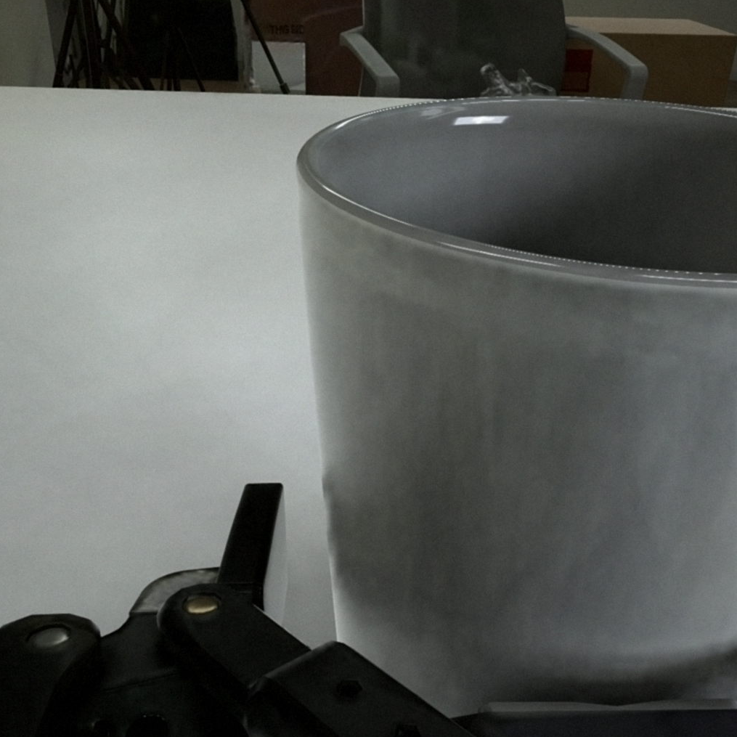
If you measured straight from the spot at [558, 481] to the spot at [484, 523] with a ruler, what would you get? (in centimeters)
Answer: 1.1 centimeters
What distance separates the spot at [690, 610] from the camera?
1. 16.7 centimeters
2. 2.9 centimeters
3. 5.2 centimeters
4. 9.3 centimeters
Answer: 4. 9.3 centimeters
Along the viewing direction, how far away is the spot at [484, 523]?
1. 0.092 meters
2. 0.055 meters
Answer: 1. 0.092 meters
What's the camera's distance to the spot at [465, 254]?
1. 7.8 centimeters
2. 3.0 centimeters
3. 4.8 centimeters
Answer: 1. 7.8 centimeters
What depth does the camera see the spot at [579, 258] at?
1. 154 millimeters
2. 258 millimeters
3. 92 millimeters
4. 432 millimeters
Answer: 1. 154 millimeters
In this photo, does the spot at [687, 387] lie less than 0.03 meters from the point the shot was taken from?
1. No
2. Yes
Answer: 1. No
